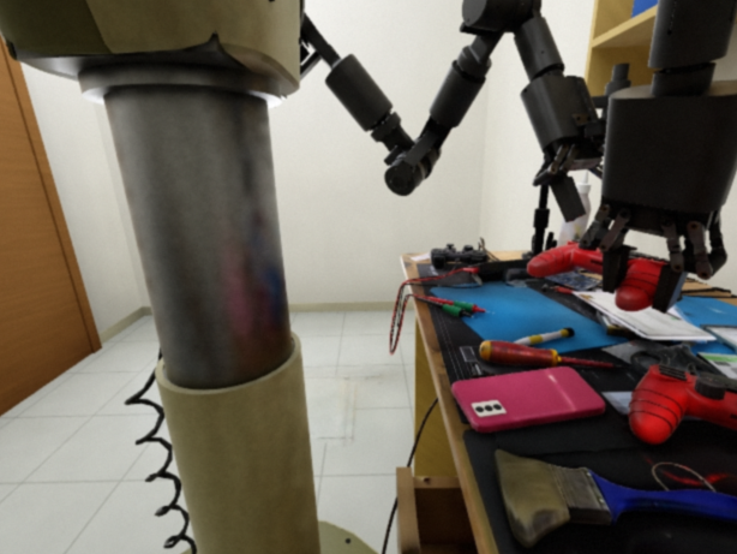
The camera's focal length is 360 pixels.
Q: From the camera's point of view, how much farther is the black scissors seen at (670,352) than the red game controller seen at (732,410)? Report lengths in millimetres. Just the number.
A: 153
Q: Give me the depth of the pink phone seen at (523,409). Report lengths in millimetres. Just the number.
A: 386
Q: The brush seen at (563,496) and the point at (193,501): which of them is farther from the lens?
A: point at (193,501)
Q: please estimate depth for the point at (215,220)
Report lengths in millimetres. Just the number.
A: 309
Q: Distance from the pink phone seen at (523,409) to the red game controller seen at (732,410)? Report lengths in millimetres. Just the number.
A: 178
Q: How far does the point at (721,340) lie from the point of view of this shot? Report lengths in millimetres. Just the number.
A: 522
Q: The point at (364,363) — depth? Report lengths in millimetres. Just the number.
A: 2170
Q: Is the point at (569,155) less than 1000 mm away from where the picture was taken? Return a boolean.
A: True
